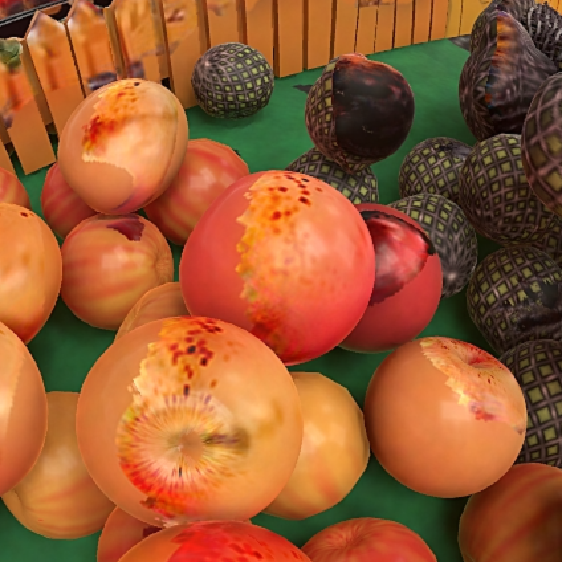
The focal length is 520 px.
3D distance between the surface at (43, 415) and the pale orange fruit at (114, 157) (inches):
5.8
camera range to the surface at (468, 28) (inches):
27.5
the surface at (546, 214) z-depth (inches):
11.2
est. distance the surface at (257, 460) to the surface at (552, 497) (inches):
5.8
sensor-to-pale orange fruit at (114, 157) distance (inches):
10.3
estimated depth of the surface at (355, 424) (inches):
9.0
